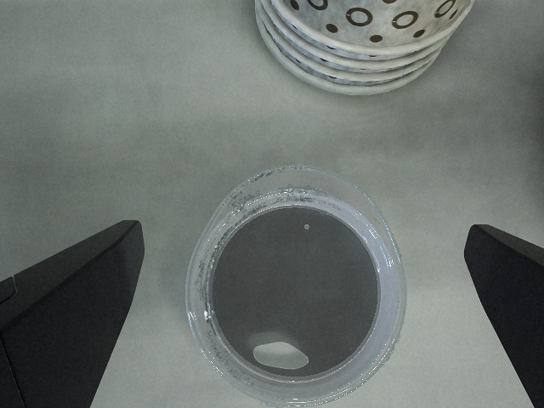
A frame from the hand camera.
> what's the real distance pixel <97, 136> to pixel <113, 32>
5.0 cm.
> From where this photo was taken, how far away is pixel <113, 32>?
19.4 cm.
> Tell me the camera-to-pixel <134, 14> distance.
19.6 cm.
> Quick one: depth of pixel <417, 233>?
17.3 cm.
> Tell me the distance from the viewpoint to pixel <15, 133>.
18.1 cm.
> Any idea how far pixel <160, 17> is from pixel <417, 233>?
14.8 cm.
